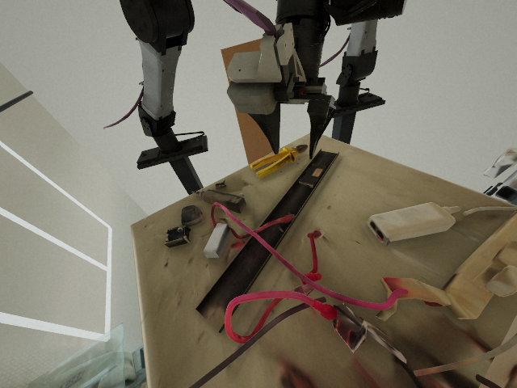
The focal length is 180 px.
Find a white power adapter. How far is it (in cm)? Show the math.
Position in the image: (409, 217)
Edge pixels: (411, 207), (418, 236)
Apparent size = √((418 − 411)² + (236 − 207)²) = 30 px
Actual size ≈ 4.4 cm
Distance from the camera = focal length × actual size ÷ apparent size = 180 × 4.4 ÷ 30 = 26.4 cm
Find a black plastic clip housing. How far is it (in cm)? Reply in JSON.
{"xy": [175, 237], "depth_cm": 34.5}
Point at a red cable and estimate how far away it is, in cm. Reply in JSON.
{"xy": [305, 277], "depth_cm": 21.8}
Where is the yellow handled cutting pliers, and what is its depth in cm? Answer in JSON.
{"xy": [281, 155], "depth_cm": 47.5}
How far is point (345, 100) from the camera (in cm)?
61.0
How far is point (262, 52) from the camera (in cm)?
12.9
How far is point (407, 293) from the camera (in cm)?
20.2
